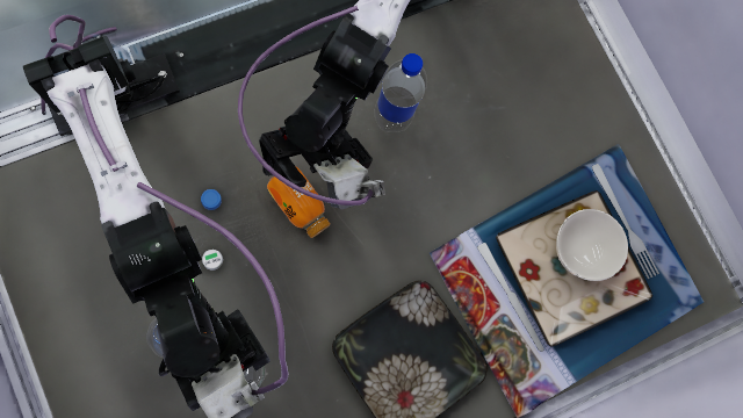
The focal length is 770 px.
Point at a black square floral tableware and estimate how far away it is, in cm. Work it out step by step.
Location: (428, 347)
Edges: (373, 307), (445, 410)
Size in pixels = √((445 − 373)² + (410 − 307)²) = 126 px
Actual size ≈ 19.7 cm
Depth = focal length × actual size / size in pixels = 770 × 19.7 / 126 = 120.4 cm
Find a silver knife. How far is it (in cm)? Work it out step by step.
Location: (498, 275)
Edges: (480, 244), (544, 350)
Size in pixels = √((544 − 480)² + (350 − 244)²) = 124 px
Actual size ≈ 20.2 cm
Depth = focal length × actual size / size in pixels = 770 × 20.2 / 124 = 125.4 cm
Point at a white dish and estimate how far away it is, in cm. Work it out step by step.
Location: (589, 256)
Edges: (556, 244), (628, 244)
Size in pixels = 628 − 556 = 72 px
Actual size ≈ 12.0 cm
Depth = focal length × actual size / size in pixels = 770 × 12.0 / 72 = 128.3 cm
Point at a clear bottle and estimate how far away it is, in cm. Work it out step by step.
Location: (406, 94)
Edges: (380, 90), (417, 104)
Size in pixels = √((417 − 380)² + (104 − 90)²) = 40 px
Actual size ≈ 6.3 cm
Depth = focal length × actual size / size in pixels = 770 × 6.3 / 40 = 121.3 cm
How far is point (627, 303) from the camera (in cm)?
127.6
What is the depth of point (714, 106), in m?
1.305
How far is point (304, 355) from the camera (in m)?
1.222
